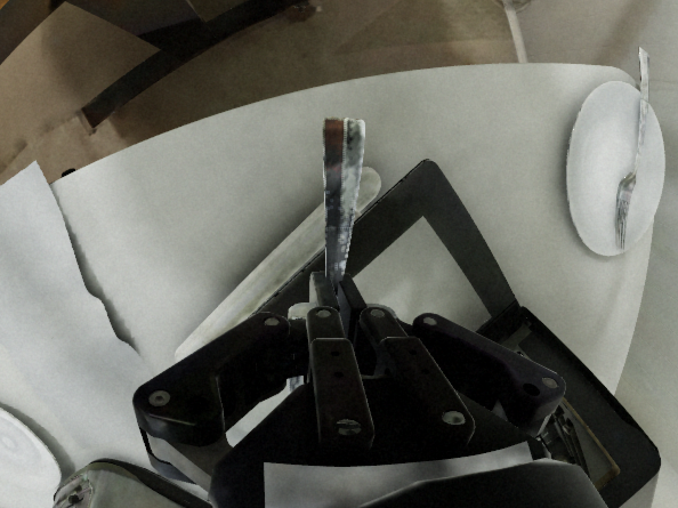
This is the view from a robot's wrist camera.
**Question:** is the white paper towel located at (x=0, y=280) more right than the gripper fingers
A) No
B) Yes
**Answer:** A

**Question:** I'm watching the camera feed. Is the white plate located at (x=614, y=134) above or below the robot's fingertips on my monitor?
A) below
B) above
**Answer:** B

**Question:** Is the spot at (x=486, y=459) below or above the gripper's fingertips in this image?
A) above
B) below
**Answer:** B

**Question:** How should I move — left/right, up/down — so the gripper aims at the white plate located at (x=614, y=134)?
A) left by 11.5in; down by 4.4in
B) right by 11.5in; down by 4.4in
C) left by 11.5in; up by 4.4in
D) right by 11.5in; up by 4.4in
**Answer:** D

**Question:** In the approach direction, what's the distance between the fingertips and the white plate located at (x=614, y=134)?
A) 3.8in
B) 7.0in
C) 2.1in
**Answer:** A

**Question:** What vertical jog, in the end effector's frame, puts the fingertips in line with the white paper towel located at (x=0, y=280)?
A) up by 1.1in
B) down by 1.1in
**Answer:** B

